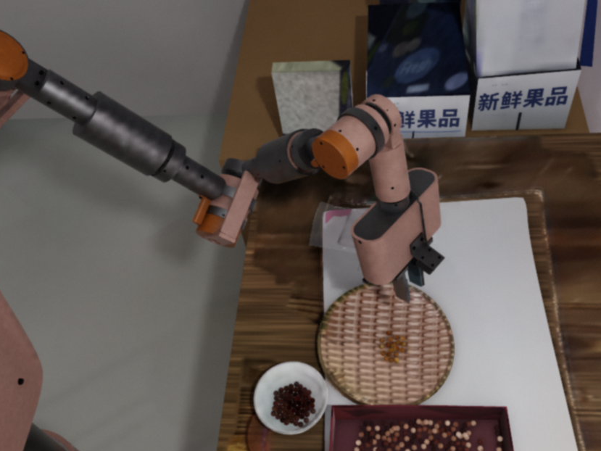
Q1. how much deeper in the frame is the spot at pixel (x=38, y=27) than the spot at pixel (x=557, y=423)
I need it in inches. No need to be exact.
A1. 50

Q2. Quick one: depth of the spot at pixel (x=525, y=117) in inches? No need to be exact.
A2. 55

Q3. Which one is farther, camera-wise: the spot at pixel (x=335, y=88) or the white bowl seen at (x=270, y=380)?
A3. spot at pixel (x=335, y=88)

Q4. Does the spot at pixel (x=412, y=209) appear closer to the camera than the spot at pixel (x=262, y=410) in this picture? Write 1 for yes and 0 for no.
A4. 1

